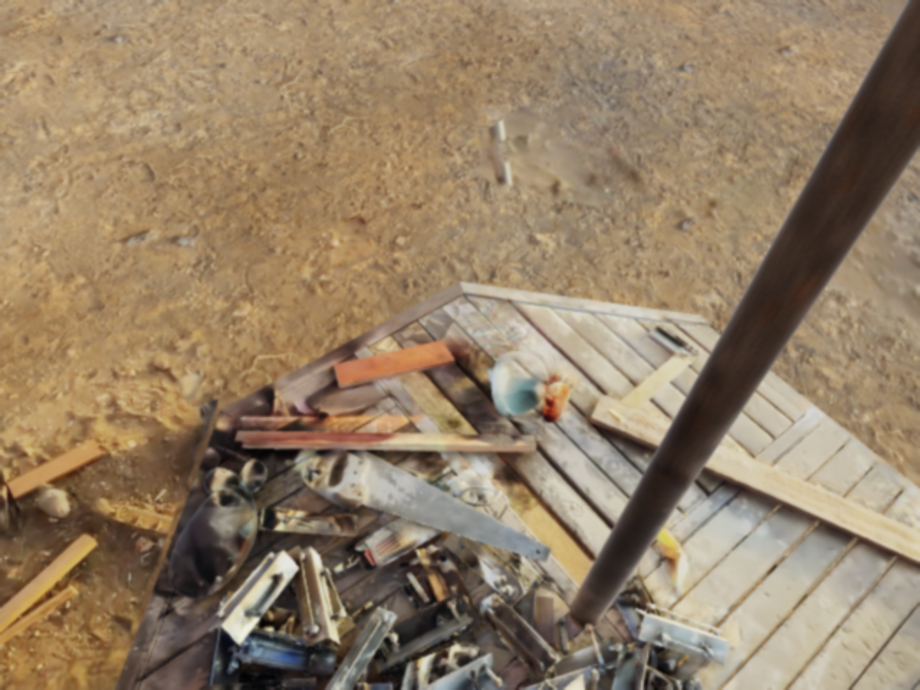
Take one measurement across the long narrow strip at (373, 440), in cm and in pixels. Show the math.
Actual size ≈ 59.3 cm
Endpoints: (234, 439), (536, 443)
Size in the image = √((536 − 234)² + (443 − 439)²) = 302 px
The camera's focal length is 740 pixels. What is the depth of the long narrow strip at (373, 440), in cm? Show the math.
Depth = focal length × actual size / size in the image = 740 × 59.3 / 302 = 145.3 cm
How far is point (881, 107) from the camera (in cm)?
50.0
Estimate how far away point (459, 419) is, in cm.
154.2
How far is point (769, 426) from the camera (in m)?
1.594
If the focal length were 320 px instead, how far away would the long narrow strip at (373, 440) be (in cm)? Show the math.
Depth = focal length × actual size / size in the image = 320 × 59.3 / 302 = 62.8 cm
